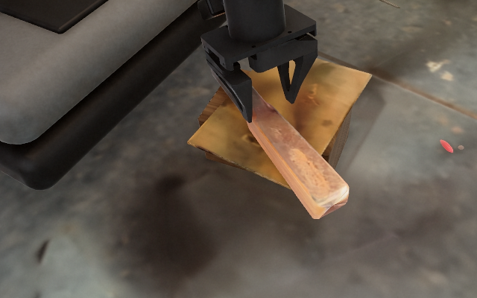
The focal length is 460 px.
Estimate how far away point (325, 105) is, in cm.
61.5
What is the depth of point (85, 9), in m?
0.602
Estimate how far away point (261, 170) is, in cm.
55.2
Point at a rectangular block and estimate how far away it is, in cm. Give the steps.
Location: (294, 150)
Endpoints: (273, 163), (305, 140)
Size in the image = √((305 − 273)² + (163 − 140)²) = 39 px
True size ≈ 4.7 cm
Distance = focal length × true size ÷ size in the image = 460 × 4.7 ÷ 39 = 55.4 cm
